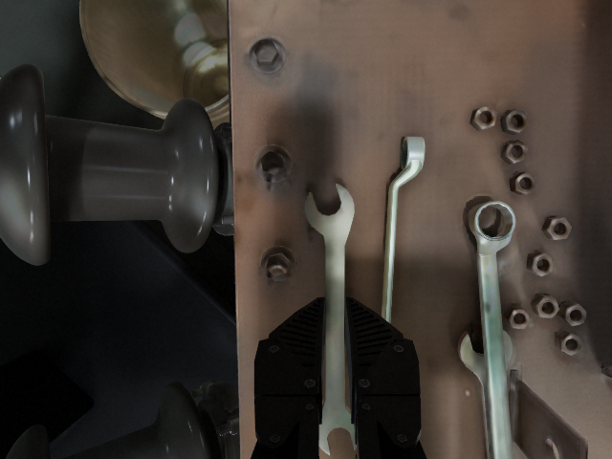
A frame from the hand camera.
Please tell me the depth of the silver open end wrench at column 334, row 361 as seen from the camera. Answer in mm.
203 millimetres.
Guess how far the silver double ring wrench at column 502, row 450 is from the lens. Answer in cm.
22.4 centimetres.
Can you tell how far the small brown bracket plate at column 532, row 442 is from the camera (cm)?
21.4 centimetres.
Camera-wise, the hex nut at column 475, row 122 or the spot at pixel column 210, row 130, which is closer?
The hex nut at column 475, row 122.
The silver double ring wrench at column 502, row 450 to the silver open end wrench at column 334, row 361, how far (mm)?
137 millimetres.
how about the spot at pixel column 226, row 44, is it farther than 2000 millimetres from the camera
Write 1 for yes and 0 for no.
0
